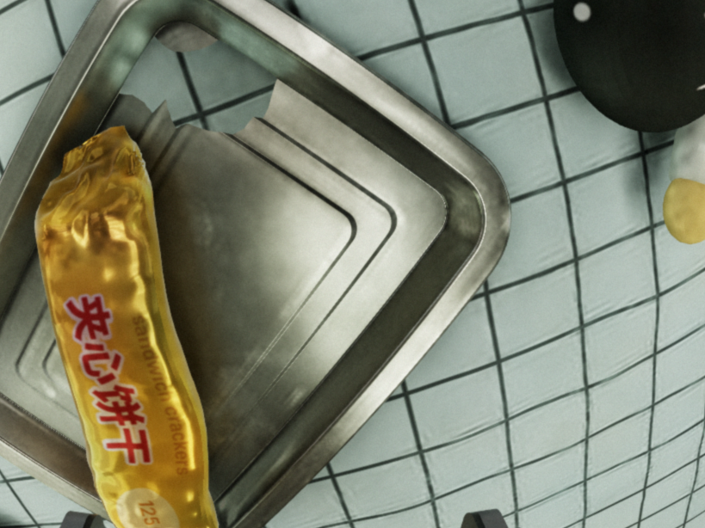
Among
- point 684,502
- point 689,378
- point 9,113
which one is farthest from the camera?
point 684,502

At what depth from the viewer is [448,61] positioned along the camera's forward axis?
0.195 metres

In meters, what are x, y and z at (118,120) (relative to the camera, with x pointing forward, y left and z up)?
(0.184, 0.090, 0.055)

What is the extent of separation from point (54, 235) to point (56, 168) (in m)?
0.048

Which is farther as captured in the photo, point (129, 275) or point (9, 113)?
point (9, 113)

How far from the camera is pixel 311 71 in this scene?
173 mm

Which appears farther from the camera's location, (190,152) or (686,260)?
(686,260)

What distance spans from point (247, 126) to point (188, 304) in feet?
0.255

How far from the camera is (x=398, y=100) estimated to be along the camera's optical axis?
177mm

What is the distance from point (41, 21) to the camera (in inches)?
6.56

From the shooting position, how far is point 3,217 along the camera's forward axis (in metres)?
0.172

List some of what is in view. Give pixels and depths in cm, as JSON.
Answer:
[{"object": "gold snack packet", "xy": [101, 302], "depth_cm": 15.6}]

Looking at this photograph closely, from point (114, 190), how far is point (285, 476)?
14.7cm

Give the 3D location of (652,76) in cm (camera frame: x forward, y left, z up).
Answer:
(14.7, -10.2, 5.8)

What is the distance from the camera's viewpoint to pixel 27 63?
171 millimetres

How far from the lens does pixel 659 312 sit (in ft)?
0.799

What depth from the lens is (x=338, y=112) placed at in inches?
7.49

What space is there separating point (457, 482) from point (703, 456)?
0.624ft
